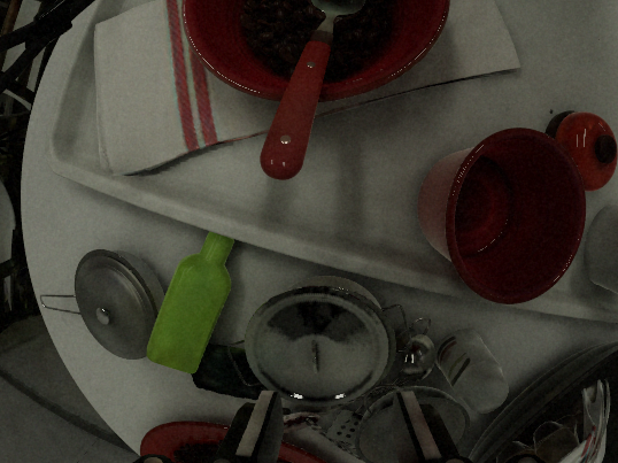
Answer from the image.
Q: Question for the scene: gripper goes 30 centimetres ahead in its facing direction — is the red mug at pixel [510, 201] still beyond it? Write 1 for yes and 0 for no.
A: 0
Q: Please give the three-axis offset from the jaws to the spot at pixel [202, 14].
A: left 8.6 centimetres, up 19.8 centimetres and forward 5.8 centimetres
Q: Which way is the red mug at pixel [510, 201] from the fingertips, left or right, and how far?
A: right 13.2 centimetres
